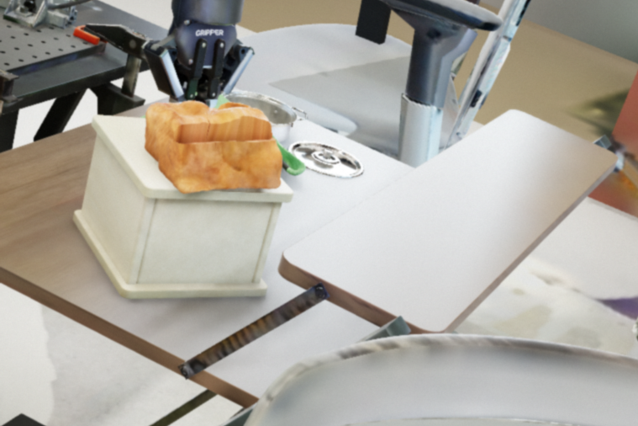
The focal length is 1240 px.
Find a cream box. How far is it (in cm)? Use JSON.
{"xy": [227, 261], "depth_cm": 116.2}
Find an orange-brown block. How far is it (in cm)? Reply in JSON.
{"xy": [203, 133], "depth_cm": 109.7}
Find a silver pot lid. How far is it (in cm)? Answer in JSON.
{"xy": [351, 167], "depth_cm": 154.8}
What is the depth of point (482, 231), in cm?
116.9
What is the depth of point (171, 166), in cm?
108.7
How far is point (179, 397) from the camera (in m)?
2.254
